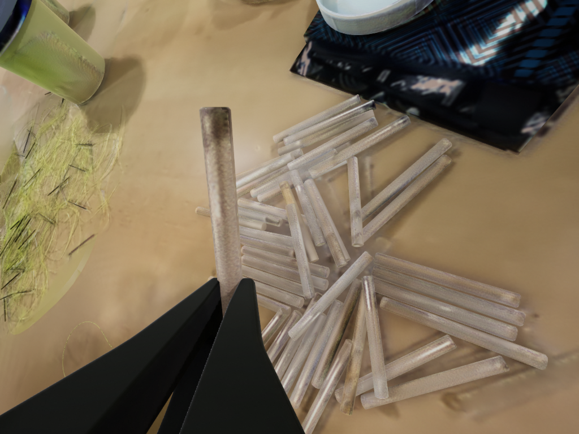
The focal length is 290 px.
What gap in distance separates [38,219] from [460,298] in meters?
0.464

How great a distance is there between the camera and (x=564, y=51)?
0.151 m

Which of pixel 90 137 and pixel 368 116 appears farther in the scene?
pixel 90 137

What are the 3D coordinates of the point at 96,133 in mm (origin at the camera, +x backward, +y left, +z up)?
(-355, 240, 104)

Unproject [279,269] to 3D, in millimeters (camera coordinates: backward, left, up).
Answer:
(-193, 7, -36)

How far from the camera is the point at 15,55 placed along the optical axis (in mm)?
308

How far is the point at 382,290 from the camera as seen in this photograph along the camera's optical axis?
0.162m

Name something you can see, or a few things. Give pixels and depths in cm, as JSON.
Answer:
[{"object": "thin translucent rod", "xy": [230, 243], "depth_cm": 7.1}]

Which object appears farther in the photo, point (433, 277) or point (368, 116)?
point (368, 116)

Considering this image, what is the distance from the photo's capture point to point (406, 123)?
18.0cm

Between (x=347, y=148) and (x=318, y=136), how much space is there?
2.8 cm

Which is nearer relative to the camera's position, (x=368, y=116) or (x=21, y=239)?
(x=368, y=116)

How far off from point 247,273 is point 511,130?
0.589 feet

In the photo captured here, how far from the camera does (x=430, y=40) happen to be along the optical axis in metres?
0.186

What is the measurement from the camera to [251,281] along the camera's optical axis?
76mm

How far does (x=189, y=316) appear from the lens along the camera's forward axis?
55 millimetres

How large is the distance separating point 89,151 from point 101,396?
1.310 feet

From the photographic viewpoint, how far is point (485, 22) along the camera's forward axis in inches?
6.79
